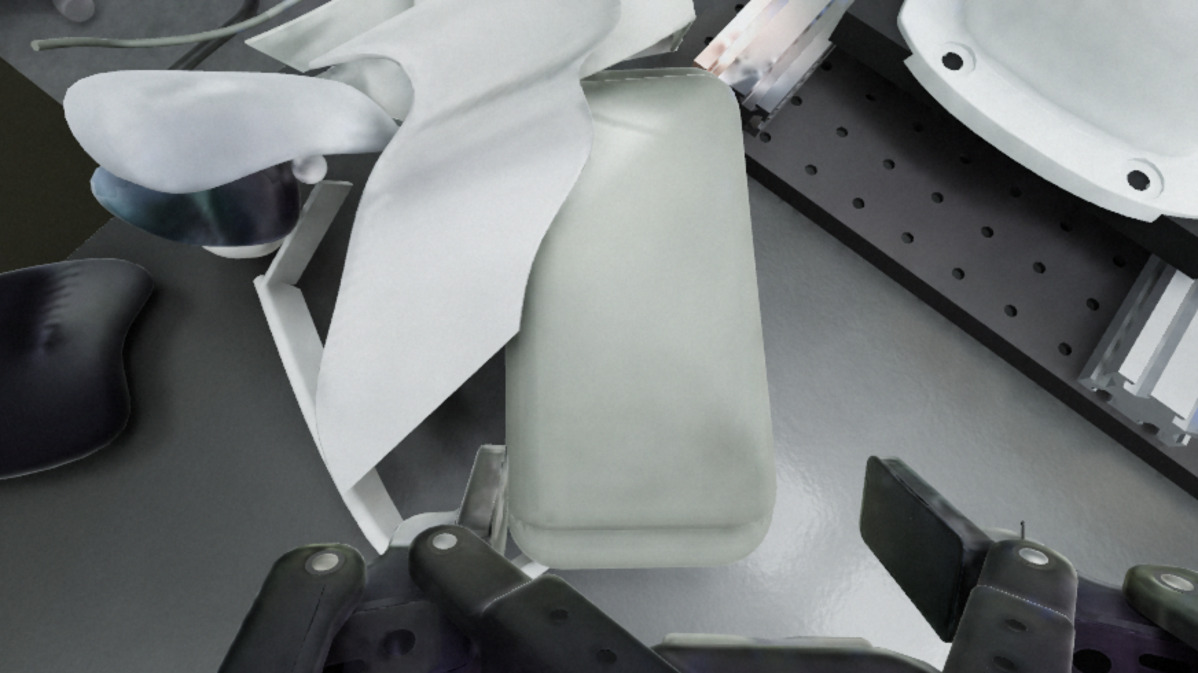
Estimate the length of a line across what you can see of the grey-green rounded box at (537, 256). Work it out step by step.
Real span ≈ 18.5 cm
Opposite edges: (254, 285), (752, 235)
Span in pixels = √((752 - 254)² + (285 - 235)²) = 501 px
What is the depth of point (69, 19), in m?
1.260
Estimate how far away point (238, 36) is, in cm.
128.3
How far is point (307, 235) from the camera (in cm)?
24.9
